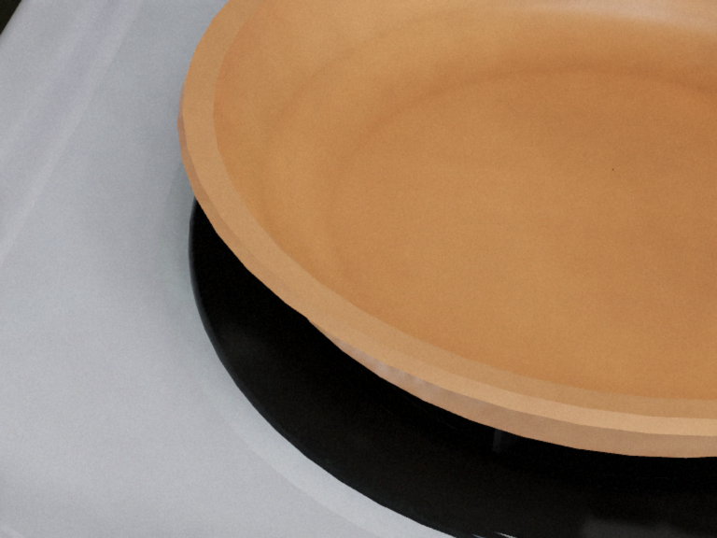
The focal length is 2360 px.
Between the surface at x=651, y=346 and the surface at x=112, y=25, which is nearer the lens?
The surface at x=651, y=346 is closer to the camera.
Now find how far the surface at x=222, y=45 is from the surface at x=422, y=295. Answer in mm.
My estimate is 67 mm.
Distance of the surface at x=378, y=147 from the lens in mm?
Approximately 507 mm.
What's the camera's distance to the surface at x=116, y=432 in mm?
Around 471 mm.
